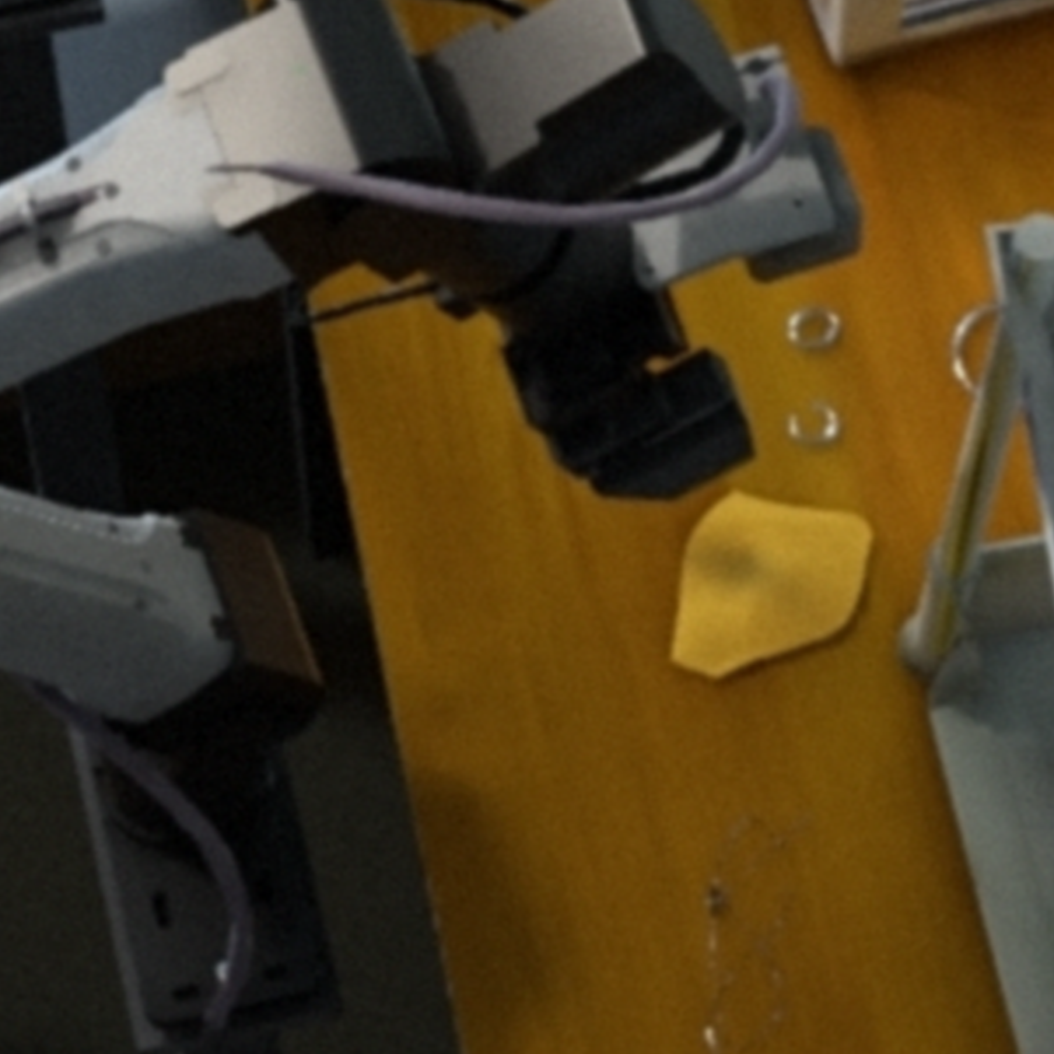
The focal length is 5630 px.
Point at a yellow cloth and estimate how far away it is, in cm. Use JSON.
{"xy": [747, 590], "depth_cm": 221.2}
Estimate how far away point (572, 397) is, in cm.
191.2
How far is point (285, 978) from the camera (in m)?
2.132
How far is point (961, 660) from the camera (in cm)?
214.4
